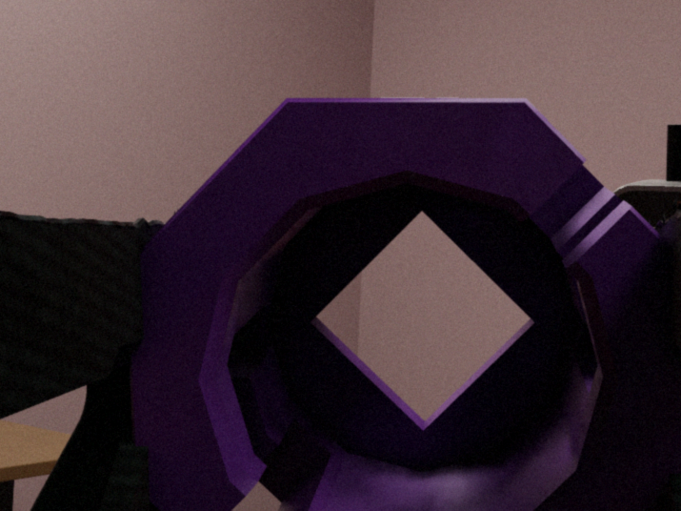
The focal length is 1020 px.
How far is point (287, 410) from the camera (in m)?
0.095
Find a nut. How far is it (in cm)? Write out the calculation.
Location: (233, 297)
Edges: (141, 304), (672, 304)
Size in pixels = 672 − 141 = 531 px
Physical size ≈ 3.9 cm
Depth = focal length × physical size ÷ size in pixels = 1020 × 3.9 ÷ 531 = 7.5 cm
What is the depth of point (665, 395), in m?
0.077
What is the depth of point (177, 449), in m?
0.078
